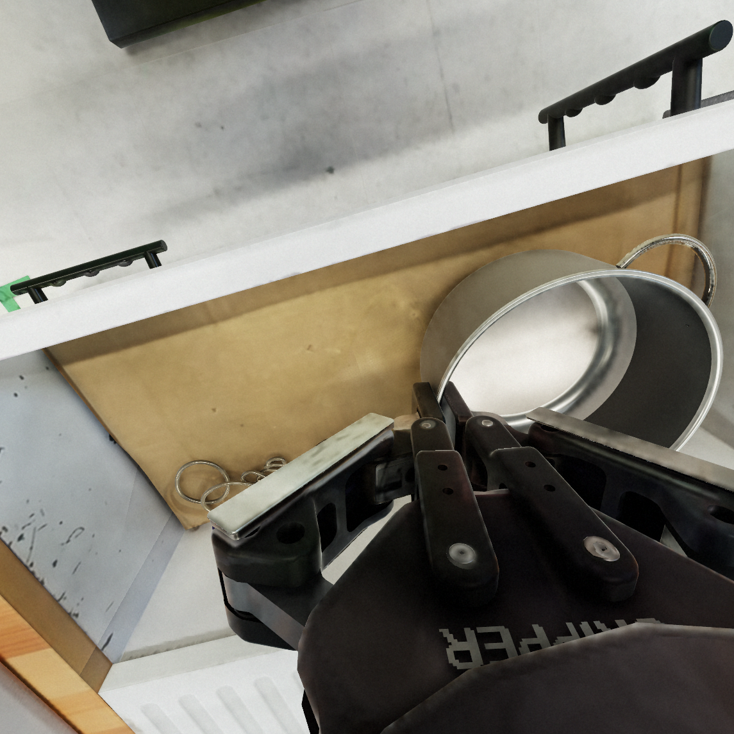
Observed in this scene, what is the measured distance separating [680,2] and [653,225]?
26.11 inches

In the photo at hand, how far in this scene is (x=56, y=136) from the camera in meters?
0.573

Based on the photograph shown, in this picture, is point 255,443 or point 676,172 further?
point 255,443

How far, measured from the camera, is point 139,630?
20.1 cm

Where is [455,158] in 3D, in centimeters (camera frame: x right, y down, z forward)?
(14.3, -33.6, 60.6)

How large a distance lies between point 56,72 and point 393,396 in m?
0.704

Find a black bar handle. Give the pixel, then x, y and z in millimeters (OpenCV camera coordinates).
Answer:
(709, 37), at (188, -181, 204)

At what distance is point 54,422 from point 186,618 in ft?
0.389

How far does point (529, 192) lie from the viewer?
0.111m

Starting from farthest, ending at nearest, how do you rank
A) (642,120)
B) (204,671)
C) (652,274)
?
(642,120), (204,671), (652,274)

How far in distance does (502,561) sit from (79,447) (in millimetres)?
213

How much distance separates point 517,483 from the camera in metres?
0.090

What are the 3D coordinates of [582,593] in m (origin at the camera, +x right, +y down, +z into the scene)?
(0.038, 0.040, 0.068)

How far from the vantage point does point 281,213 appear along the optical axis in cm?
62.8

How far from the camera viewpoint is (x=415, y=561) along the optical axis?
7.6 centimetres

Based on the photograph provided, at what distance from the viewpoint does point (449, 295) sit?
182 millimetres

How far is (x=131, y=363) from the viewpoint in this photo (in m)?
0.199

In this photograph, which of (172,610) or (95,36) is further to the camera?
(95,36)
